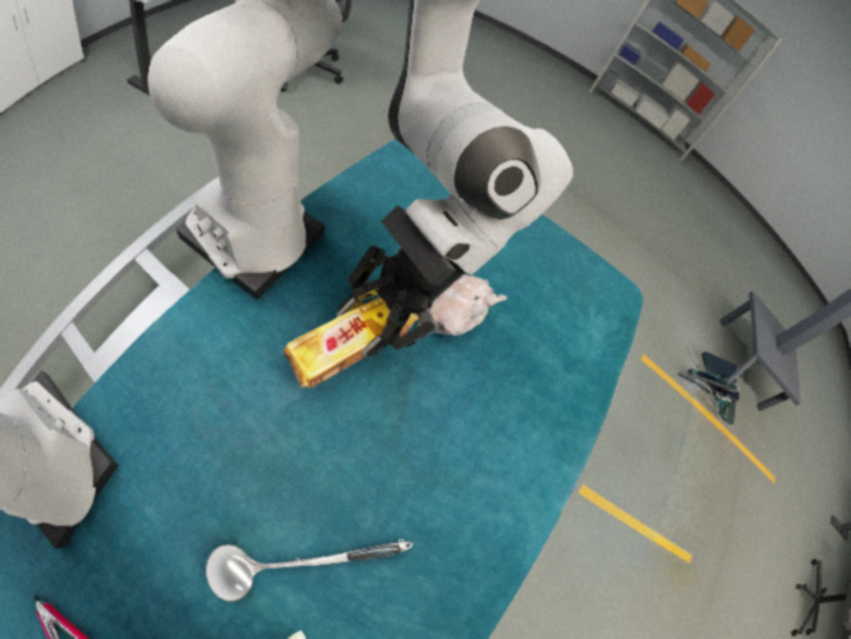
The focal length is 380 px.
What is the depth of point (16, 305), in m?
0.962
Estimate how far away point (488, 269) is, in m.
0.706
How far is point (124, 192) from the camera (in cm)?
134.9
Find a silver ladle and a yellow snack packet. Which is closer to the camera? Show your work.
Silver ladle: pixel (224, 563), depth ≈ 36.5 cm
Yellow snack packet: pixel (307, 353), depth ≈ 45.9 cm
Depths: 36.5 < 45.9
Closer: silver ladle
